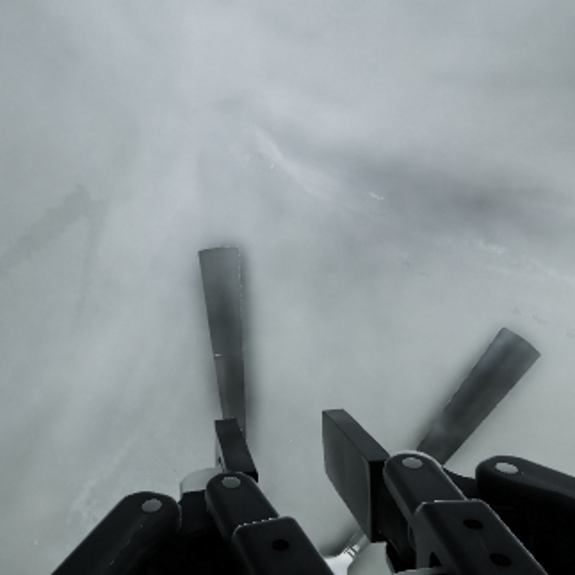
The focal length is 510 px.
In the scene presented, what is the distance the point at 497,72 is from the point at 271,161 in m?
0.103

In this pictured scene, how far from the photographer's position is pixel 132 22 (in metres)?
0.159

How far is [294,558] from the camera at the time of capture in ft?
0.271

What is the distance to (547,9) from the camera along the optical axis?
0.143m

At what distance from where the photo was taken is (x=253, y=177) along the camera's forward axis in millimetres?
244

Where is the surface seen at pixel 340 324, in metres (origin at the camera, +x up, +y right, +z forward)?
(-0.018, 0.019, 0.247)

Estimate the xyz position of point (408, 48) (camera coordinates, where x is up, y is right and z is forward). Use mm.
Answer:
(75, 33, 173)

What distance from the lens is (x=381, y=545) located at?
9.48 inches

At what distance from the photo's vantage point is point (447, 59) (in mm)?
172

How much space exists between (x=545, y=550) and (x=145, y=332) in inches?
6.60

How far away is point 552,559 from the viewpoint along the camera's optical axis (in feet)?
0.402

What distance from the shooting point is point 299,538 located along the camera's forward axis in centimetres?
8.8

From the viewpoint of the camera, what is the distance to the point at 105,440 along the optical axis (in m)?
0.228

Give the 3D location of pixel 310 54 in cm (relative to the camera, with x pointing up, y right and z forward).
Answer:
(8.5, 0.4, 19.2)
